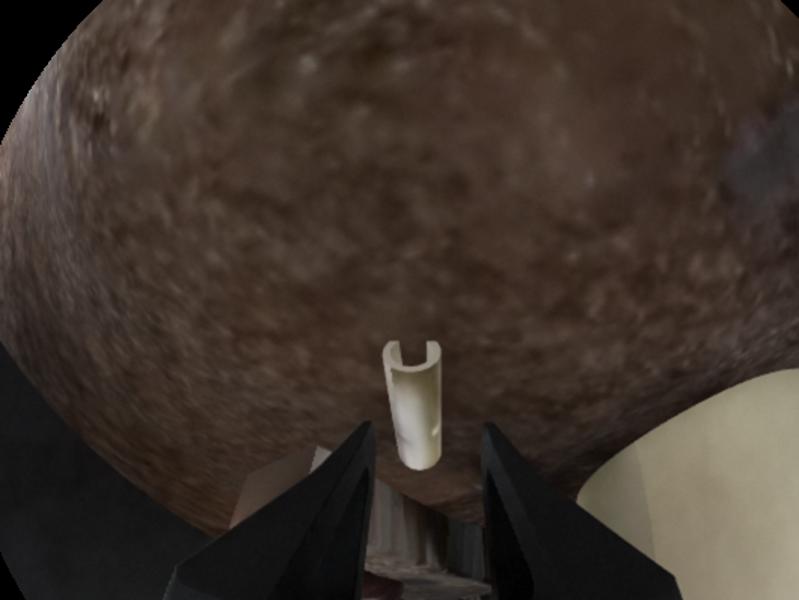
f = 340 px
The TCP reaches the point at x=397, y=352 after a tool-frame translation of 1 centimetre to the left, 3 centimetres up and 1 centimetre forward.
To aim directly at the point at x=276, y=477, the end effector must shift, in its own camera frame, down.
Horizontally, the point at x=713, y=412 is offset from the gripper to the right.
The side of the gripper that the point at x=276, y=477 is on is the left.
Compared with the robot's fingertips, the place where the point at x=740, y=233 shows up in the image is higher.
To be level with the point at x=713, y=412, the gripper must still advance 1 centimetre.
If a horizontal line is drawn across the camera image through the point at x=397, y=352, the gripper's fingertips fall below it.
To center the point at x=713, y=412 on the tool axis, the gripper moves 14 centimetres right and 1 centimetre down.
